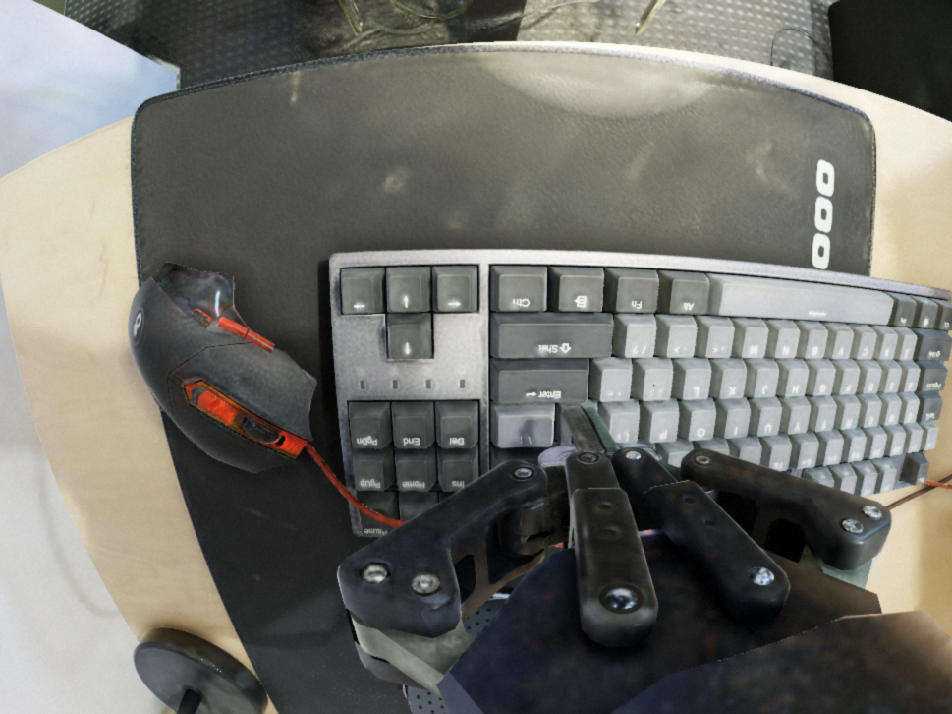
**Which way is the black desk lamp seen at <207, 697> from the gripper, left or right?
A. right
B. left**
B. left

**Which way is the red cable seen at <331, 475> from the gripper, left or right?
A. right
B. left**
B. left

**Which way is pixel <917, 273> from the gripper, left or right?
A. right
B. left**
A. right

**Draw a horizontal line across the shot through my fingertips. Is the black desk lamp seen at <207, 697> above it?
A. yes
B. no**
B. no

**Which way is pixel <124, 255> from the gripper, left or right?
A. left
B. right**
A. left

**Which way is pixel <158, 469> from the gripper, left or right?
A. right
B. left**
B. left

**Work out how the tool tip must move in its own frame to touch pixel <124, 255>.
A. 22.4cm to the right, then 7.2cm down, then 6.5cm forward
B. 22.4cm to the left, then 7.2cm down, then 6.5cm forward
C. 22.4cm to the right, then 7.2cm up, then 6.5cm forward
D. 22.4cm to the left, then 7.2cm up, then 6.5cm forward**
D. 22.4cm to the left, then 7.2cm up, then 6.5cm forward

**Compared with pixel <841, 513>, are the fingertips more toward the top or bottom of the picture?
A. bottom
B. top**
B. top

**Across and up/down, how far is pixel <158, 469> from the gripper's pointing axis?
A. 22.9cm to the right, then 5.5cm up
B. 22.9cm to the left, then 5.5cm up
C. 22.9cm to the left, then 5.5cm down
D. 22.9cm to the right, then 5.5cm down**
C. 22.9cm to the left, then 5.5cm down

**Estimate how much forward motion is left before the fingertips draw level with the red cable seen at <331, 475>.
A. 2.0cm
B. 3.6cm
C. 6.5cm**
B. 3.6cm

